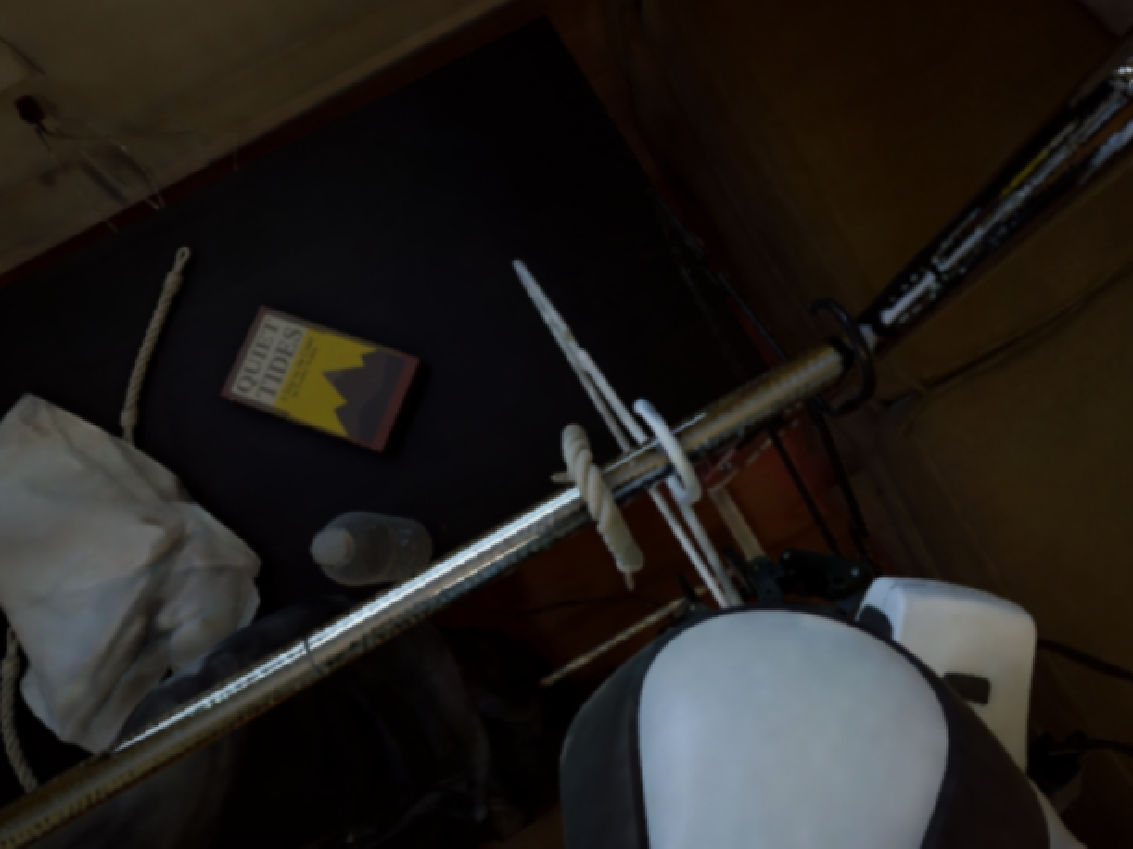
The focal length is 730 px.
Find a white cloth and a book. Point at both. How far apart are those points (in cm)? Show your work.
White cloth: at (127, 525), depth ≈ 71.6 cm
Book: at (342, 367), depth ≈ 76.9 cm
Offset across the image ≈ 24.8 cm
Depth offset = 76.9 - 71.6 = 5.3 cm
Straight-line distance = sqrt(offset across the image^2 + depth offset^2) = sqrt(24.8^2 + 5.3^2) = 25.4 cm
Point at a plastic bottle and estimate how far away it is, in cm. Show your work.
Position in the image: (408, 545)
Edge pixels: (376, 513), (376, 583)
Size in the image = 583 - 513 = 70 px
Physical size ≈ 5.8 cm
Depth = focal length * physical size / size in the image = 730 * 5.8 / 70 = 60.5 cm
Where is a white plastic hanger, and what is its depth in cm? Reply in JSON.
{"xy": [649, 412], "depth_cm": 34.3}
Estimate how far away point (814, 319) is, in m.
0.876
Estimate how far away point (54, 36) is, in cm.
100.0
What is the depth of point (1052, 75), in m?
0.851
